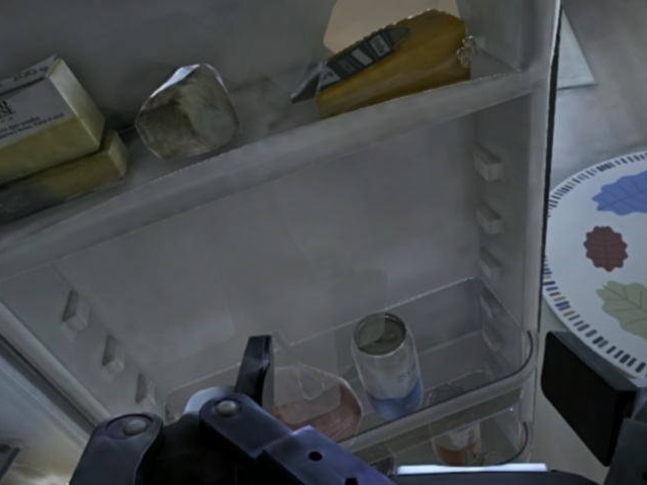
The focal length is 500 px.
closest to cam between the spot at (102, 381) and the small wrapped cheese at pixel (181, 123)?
Pretty sure it's the small wrapped cheese at pixel (181, 123).

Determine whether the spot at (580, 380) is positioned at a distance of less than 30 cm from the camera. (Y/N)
Y

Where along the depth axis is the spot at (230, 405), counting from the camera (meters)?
That's 0.109 m.

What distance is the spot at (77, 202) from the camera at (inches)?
I'd estimate 11.8 in.

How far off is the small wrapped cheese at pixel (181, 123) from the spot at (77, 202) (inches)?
It comes to 3.2 in.

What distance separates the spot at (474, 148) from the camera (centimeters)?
Depth: 44.2 cm.

